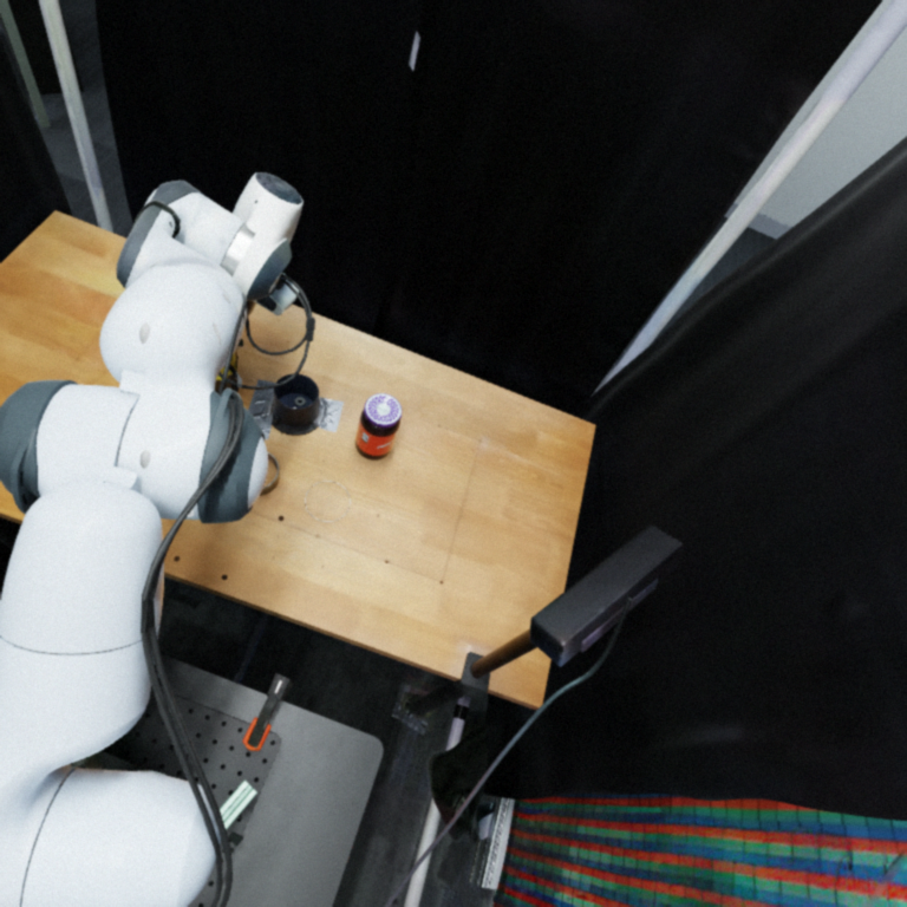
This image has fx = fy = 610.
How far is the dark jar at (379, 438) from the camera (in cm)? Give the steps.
Real size ≈ 6.9 cm
Edge pixels: (356, 432), (394, 443)
Size in pixels = √((394 - 356)² + (443 - 432)²) = 40 px
Distance = focal length · real size / size in pixels = 610 · 6.9 / 40 = 105.2 cm
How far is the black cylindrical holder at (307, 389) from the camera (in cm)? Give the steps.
Real size ≈ 7.9 cm
Edge pixels: (274, 403), (318, 406)
Size in pixels = √((318 - 274)² + (406 - 403)²) = 44 px
Distance = focal length · real size / size in pixels = 610 · 7.9 / 44 = 109.5 cm
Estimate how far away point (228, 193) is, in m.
1.435
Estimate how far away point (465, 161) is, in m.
1.209
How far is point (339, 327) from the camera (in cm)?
127.6
